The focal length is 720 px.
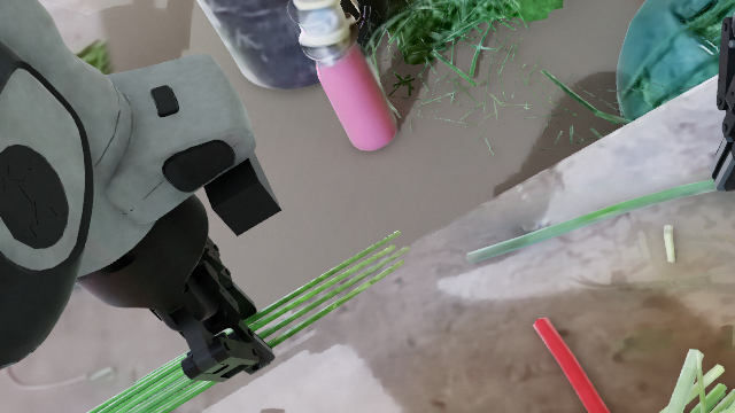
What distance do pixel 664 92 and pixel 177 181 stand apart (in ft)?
2.466

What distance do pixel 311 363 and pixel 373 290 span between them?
0.231ft

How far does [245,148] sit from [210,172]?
0.019 meters

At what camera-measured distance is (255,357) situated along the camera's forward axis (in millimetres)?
425

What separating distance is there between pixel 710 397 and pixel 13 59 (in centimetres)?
36.1

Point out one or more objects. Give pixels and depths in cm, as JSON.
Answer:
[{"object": "red tie strip", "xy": [566, 359], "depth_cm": 46.4}, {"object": "pink bottle", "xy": [376, 127], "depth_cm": 101.5}]

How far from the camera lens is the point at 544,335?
1.568ft

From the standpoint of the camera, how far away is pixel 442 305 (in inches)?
20.43

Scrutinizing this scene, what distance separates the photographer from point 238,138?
325mm

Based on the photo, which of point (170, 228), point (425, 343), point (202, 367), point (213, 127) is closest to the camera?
point (213, 127)

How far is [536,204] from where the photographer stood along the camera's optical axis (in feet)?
1.777

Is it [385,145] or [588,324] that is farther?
[385,145]

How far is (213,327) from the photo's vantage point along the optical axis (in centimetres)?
42.4

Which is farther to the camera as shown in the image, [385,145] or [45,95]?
[385,145]

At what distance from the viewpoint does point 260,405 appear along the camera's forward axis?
1.709 ft

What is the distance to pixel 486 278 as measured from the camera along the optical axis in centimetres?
52.0

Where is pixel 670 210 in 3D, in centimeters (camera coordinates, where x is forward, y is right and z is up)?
(50.3, 21.0, -0.3)

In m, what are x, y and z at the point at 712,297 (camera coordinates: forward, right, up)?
(0.459, 0.219, -0.058)
